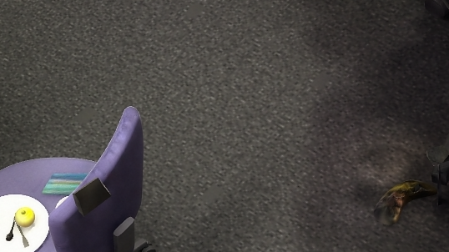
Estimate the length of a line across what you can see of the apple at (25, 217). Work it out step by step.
Actual span ≈ 6.4 cm
Edge pixels: (25, 207), (25, 227)
Span in pixels = 227 − 207 = 20 px
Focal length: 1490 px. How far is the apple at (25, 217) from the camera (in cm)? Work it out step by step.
Depth = focal length × actual span ÷ span in pixels = 1490 × 6.4 ÷ 20 = 476.8 cm
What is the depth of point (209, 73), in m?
5.716
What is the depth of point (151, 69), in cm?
577.0
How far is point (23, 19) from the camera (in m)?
6.042
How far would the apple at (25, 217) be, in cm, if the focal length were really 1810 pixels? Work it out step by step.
Depth = focal length × actual span ÷ span in pixels = 1810 × 6.4 ÷ 20 = 579.2 cm
